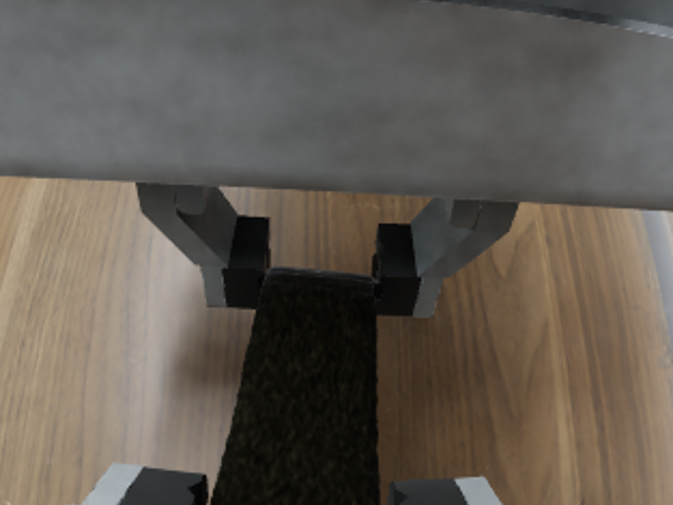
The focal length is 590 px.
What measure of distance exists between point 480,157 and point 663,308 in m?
0.251

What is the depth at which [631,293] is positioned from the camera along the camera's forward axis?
11.49 inches

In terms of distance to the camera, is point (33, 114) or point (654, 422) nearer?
point (33, 114)

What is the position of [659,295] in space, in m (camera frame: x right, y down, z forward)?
(0.178, 0.026, 0.292)

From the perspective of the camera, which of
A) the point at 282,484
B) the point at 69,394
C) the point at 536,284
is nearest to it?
the point at 282,484

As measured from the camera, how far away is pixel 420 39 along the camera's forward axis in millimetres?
82

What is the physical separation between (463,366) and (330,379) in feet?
0.596

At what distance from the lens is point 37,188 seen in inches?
11.73

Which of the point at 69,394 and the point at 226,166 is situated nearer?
the point at 226,166

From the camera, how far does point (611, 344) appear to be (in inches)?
10.97

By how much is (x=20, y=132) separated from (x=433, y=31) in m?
0.072

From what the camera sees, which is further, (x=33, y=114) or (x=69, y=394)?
(x=69, y=394)

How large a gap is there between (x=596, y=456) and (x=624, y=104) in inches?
8.62

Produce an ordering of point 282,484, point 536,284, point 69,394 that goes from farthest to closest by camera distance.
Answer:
point 536,284
point 69,394
point 282,484

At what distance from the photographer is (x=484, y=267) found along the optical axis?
29.4 centimetres

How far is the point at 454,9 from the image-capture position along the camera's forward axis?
0.079 meters

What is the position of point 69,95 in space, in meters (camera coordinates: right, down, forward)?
(-0.044, -0.026, 0.088)

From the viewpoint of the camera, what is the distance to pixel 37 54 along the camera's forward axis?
0.082m

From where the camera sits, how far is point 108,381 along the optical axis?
25.6cm

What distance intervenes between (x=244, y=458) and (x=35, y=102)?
6.8 cm

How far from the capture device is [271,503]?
0.078 metres

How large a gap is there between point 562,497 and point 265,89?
0.787 ft

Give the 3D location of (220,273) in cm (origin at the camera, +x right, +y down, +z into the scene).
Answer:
(-2.6, 0.5, 13.2)
